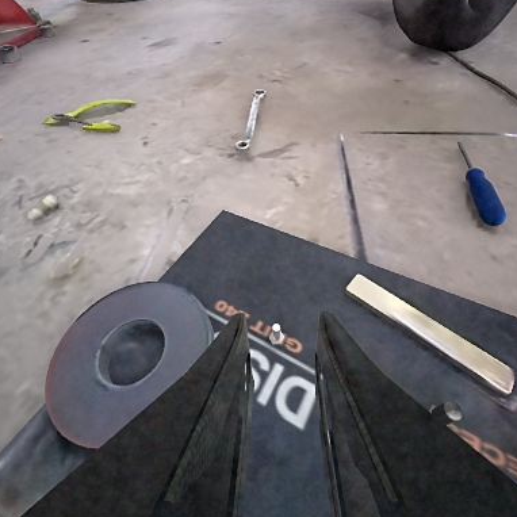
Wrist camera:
end effector tip to the pale yellow bar seen at column 489, row 367 distance ... 16.1 centimetres
end effector tip to point column 18, row 352 distance ... 21.4 centimetres
end effector tip to point column 57, row 280 distance ... 22.9 centimetres
